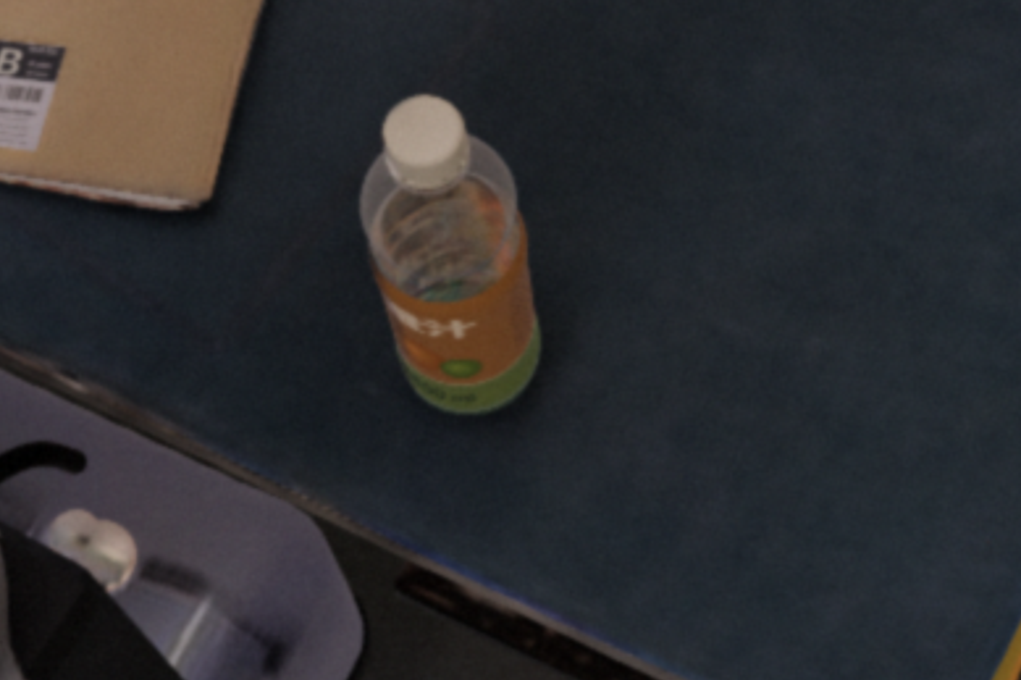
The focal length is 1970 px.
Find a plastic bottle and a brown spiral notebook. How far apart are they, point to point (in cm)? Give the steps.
Plastic bottle: at (460, 232), depth ≈ 73.1 cm
Brown spiral notebook: at (43, 43), depth ≈ 96.4 cm
Difference across the image ≈ 23.7 cm
Depth difference = 96.4 - 73.1 = 23.3 cm
Total distance = sqrt(difference across the image^2 + depth difference^2) = sqrt(23.7^2 + 23.3^2) = 33.2 cm
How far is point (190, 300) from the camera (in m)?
0.92
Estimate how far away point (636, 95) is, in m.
0.95
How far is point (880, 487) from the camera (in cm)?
86.2
